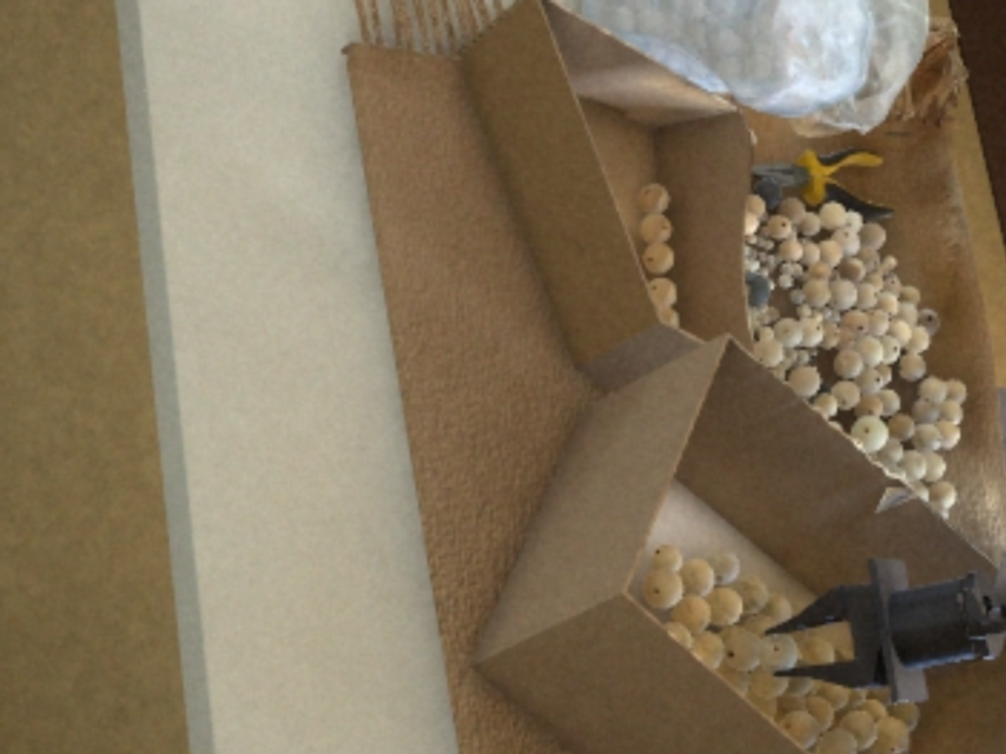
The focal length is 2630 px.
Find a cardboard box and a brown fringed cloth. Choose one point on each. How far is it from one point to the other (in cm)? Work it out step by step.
Cardboard box: pixel (577, 136), depth: about 196.0 cm
Brown fringed cloth: pixel (454, 308), depth: about 194.9 cm
Difference in the image plane: about 15.8 cm
Depth difference = 196.0 - 194.9 = 1.1 cm
Straight-line distance = sqrt(difference in the image plane^2 + depth difference^2) = sqrt(15.8^2 + 1.1^2) = 15.8 cm
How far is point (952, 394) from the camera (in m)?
2.270
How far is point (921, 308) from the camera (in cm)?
230.9
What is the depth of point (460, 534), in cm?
188.3
